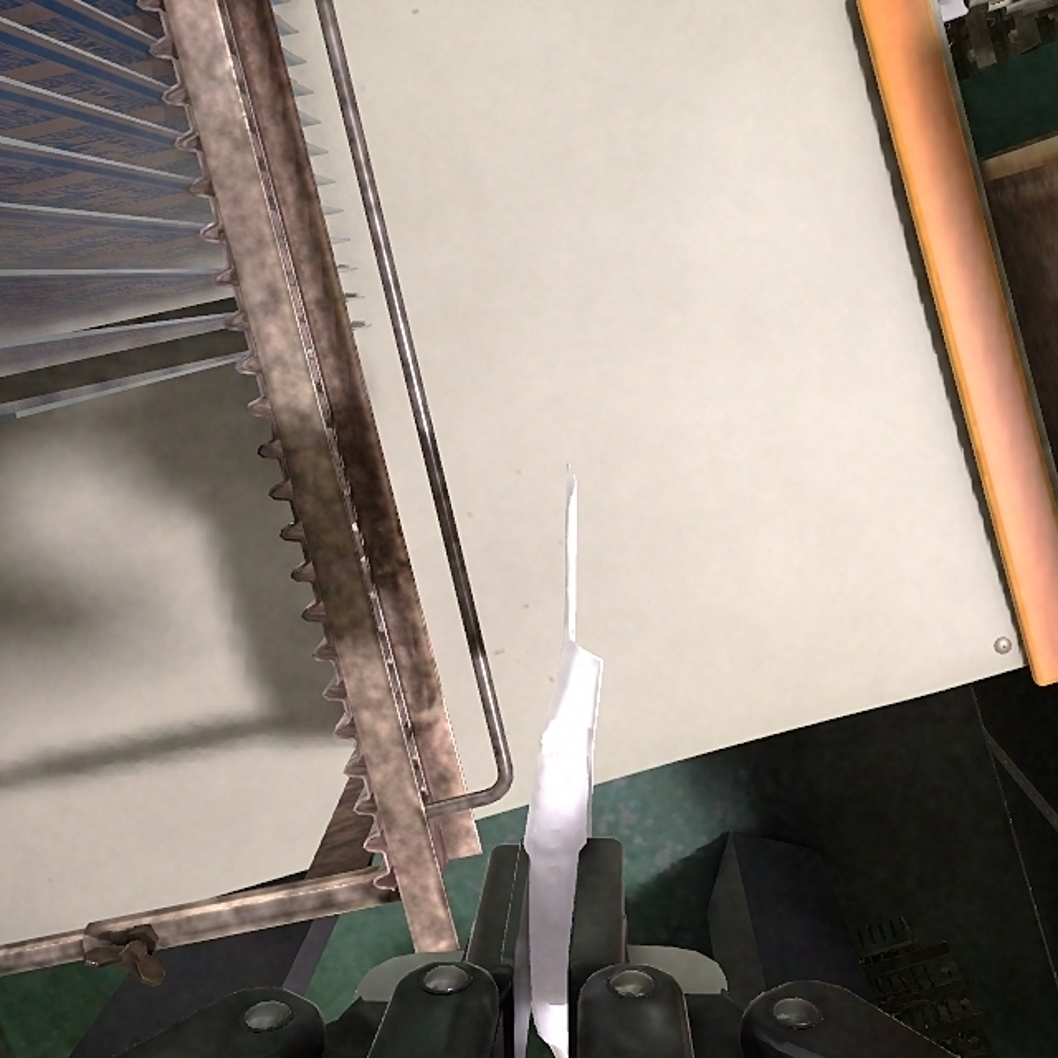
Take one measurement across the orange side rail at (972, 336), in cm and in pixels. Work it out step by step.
Real size ≈ 3.2 cm
Edge pixels: (945, 344), (1011, 327)
Size in the image = √((1011 − 945)² + (344 − 327)²) = 68 px
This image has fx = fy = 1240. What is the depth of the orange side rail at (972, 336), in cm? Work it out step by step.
Depth = focal length × real size / size in the image = 1240 × 3.2 / 68 = 58.4 cm
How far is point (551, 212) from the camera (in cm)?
60.7
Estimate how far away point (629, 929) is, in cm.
155.5
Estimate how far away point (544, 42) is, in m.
0.59
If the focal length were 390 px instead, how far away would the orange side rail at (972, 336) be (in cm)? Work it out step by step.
Depth = focal length × real size / size in the image = 390 × 3.2 / 68 = 18.4 cm
